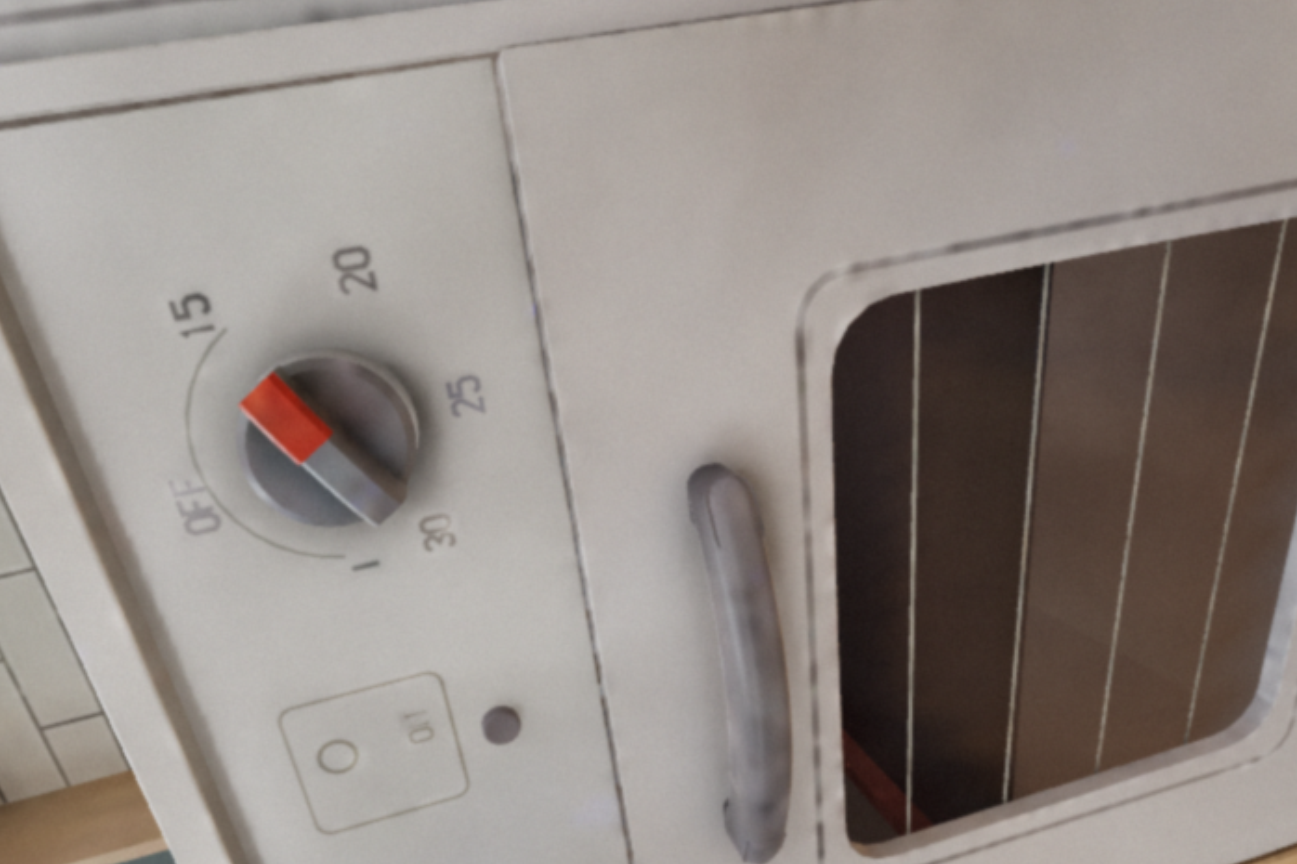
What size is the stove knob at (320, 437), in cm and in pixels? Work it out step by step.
Real span ≈ 3.8 cm
Edges: (236, 437), (418, 437)
Apparent span = 418 − 236 = 182 px
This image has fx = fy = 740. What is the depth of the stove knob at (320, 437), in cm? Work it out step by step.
Distance = focal length × real span / apparent span = 740 × 3.8 / 182 = 15.5 cm
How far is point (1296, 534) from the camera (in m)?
0.260
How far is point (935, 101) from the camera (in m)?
0.176
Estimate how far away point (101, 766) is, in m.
0.474
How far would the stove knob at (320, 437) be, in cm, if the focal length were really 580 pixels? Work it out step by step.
Distance = focal length × real span / apparent span = 580 × 3.8 / 182 = 12.1 cm
